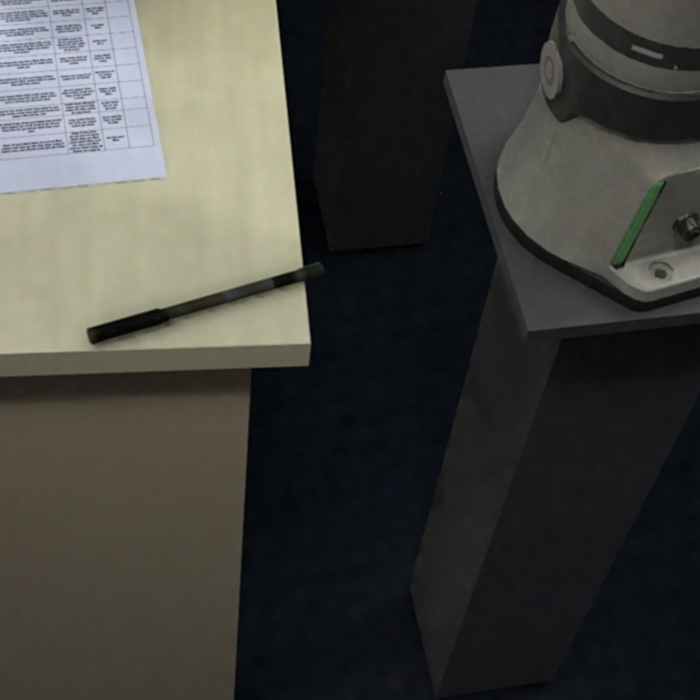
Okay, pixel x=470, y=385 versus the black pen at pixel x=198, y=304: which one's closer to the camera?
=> the black pen at pixel x=198, y=304
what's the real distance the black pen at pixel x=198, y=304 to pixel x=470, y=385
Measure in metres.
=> 0.43 meters
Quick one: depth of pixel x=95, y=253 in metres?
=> 0.89 meters
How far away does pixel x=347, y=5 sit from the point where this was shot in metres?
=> 1.58 meters
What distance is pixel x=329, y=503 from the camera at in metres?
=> 1.65 meters
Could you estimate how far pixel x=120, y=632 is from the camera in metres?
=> 1.23 meters
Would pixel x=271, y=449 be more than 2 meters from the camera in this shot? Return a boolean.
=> false
